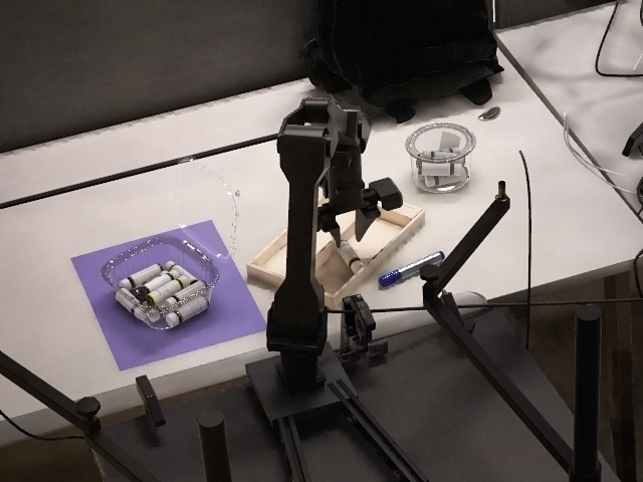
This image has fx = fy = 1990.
[request] depth from camera for the black backpack at x=418, y=67
Answer in metres.
[reply] The z-distance from the camera to the black backpack at x=418, y=67 is 3.72 metres.
[request] How far is the clear round tub at x=434, y=175 from me, looking through this camera, in metres?
[reply] From where the picture was taken, the clear round tub at x=434, y=175 is about 3.54 metres away.
[request] What's the depth to the blue marker at x=407, y=268, in metres?
[reply] The picture puts the blue marker at x=407, y=268 at a depth of 3.38 metres.
[request] Based on this photo, what's the distance between the clear plastic box at x=188, y=256 and the black backpack at x=418, y=67, in metres?
[reply] The Euclidean distance from the clear plastic box at x=188, y=256 to the black backpack at x=418, y=67 measures 0.64 metres.
[request] Which one is more in the foreground, pixel x=271, y=415 or pixel x=327, y=39?
[reply] In this photo, of pixel x=271, y=415 and pixel x=327, y=39, the one closer to the camera is pixel x=271, y=415.
[request] How do pixel x=155, y=419 and pixel x=380, y=26 compare, which is closer to the camera?
[reply] Measured from the camera, the closer of pixel x=155, y=419 and pixel x=380, y=26 is pixel x=155, y=419.
[request] How far is the clear round tub at x=434, y=175 away from the blue marker at x=407, y=268, in metres?
[reply] The straight-line distance between the clear round tub at x=434, y=175 and the blue marker at x=407, y=268 is 0.24 metres.
